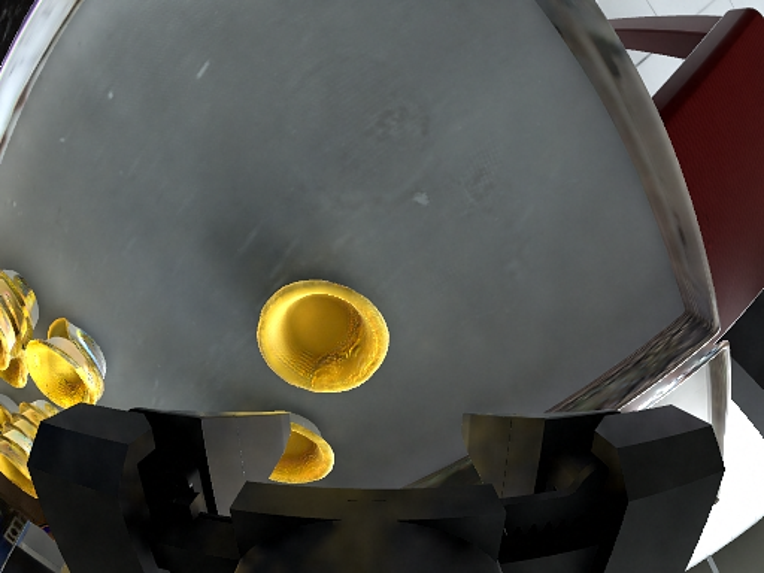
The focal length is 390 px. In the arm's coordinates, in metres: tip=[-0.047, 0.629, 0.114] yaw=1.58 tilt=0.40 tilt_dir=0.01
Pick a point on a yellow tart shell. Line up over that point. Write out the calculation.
Yellow tart shell: at (330, 317)
Spot straight below the gripper: (377, 351)
Error right in the image ≈ -0.025 m
Error up in the image ≈ 0.024 m
Image right, in the arm's axes = (cos(yaw), sin(yaw)) = (cos(1.58), sin(1.58)) = (-0.009, 1.000)
Image up, in the arm's axes = (-sin(yaw), cos(yaw)) = (-1.000, -0.009)
Move = error right × image right + error up × image up = -0.025 × (-0.009, 1.000) + 0.024 × (-1.000, -0.009) = (-0.024, -0.025) m
Goal = tip + move = (-0.047, 0.629) + (-0.024, -0.025) = (-0.071, 0.604) m
Length of the move = √((-0.024)² + (-0.025)²) = 0.035 m
Lined up before moving (within 0.02 m)? 0.035 ≥ 0.02, so no
